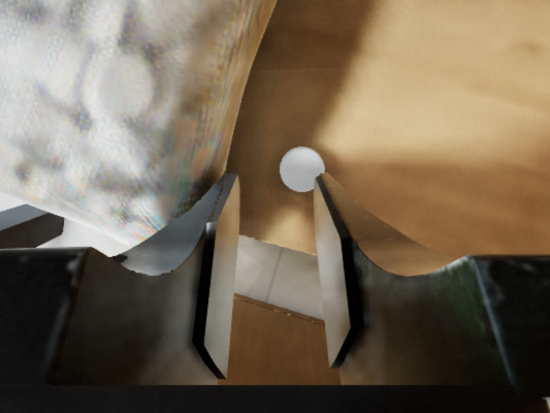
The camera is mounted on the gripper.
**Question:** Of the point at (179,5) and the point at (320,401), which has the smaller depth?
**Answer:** the point at (320,401)

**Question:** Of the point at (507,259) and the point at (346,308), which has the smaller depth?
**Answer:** the point at (507,259)

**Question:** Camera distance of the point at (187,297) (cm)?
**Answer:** 8.1 centimetres

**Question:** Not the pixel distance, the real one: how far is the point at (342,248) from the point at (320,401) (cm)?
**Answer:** 6.2 centimetres

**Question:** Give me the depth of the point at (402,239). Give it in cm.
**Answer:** 9.1 centimetres

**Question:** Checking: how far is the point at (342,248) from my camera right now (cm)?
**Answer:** 9.3 centimetres

